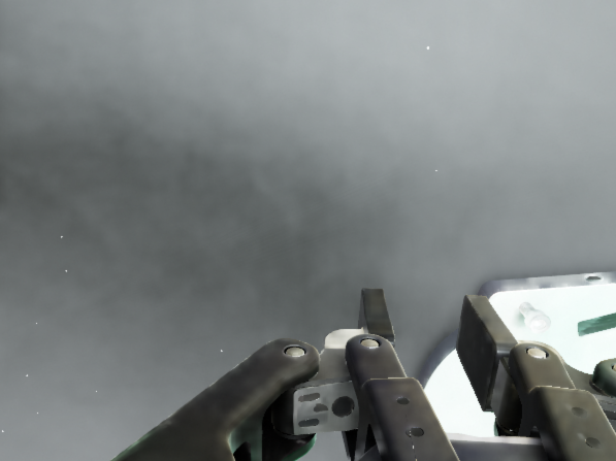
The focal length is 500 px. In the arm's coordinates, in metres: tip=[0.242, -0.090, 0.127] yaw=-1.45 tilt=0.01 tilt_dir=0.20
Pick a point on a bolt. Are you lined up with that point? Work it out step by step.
Bolt: pixel (539, 320)
Spot straight below the gripper: (381, 216)
Offset right in the image ≈ 0.092 m
Offset up in the image ≈ -0.046 m
Image right, in the arm's axes = (cos(yaw), sin(yaw)) = (cos(-1.45), sin(-1.45)) = (0.121, -0.993)
Image up, in the arm's axes = (-sin(yaw), cos(yaw)) = (0.993, 0.121)
Move = offset right * image right + offset up * image up = 0.092 * (0.121, -0.993) + (-0.046) * (0.993, 0.121) = (-0.035, -0.097) m
New position = tip + move = (0.242, -0.090) + (-0.035, -0.097) = (0.207, -0.187) m
Length of the move = sqrt((-0.035)^2 + (-0.097)^2) = 0.103 m
Lined up (within 0.02 m)? 0.103 >= 0.02, so no
